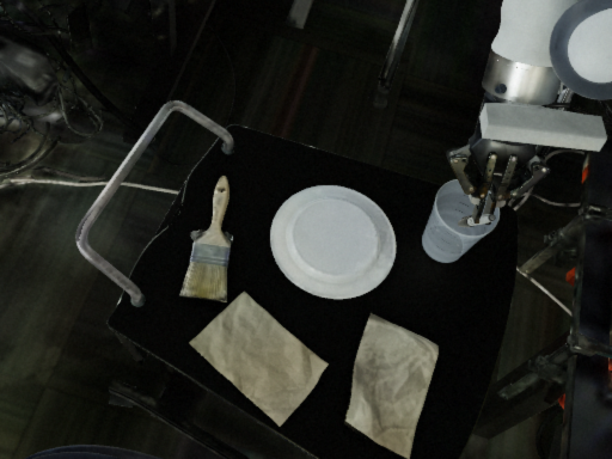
How much further from the camera does point 8,54 appear to be than the paintbrush at pixel 201,286?
A: 2.1 feet B: 6.1 feet C: 3.0 feet D: 4.3 feet
C
what depth is the white plate at pixel 312,231 at
A: 1.8 feet B: 6.2 feet C: 1.0 feet D: 3.3 feet
D
Tell me the distance from the viewpoint to the beige rectangular sheet at pixel 397,355.
A: 3.1 feet B: 5.6 feet
A
From the camera, how far is point 96,115?
A: 4.3 feet B: 6.0 feet C: 8.5 feet D: 3.1 feet
B
Taking point 120,440 as the closer one, how much farther is point 155,31?
A: 2.1 feet B: 1.3 feet
B
Quick one: depth of point 383,7?
A: 7.4 feet B: 2.7 feet C: 4.5 feet D: 12.2 feet
A
Point 172,128 further away than point 101,454?
A: Yes B: No
A
